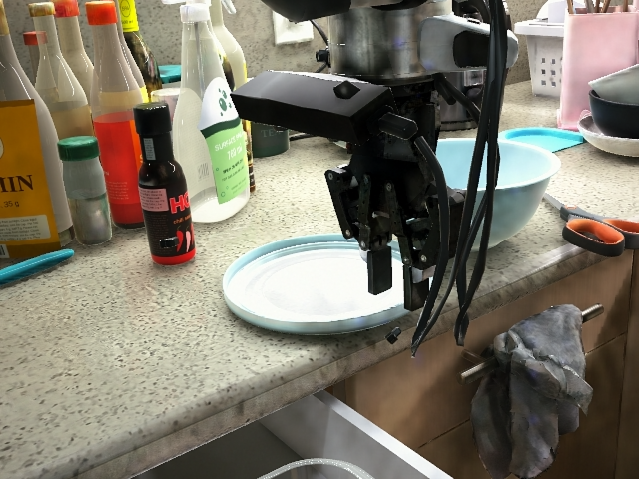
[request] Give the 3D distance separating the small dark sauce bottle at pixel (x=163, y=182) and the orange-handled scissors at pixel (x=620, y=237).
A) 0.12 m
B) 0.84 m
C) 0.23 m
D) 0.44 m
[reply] D) 0.44 m
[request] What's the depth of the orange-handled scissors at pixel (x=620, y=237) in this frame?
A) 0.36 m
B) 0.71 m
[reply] B) 0.71 m
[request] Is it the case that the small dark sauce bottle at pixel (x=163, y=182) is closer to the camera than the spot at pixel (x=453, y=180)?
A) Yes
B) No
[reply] A) Yes
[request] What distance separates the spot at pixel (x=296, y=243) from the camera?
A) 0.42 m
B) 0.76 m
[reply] B) 0.76 m
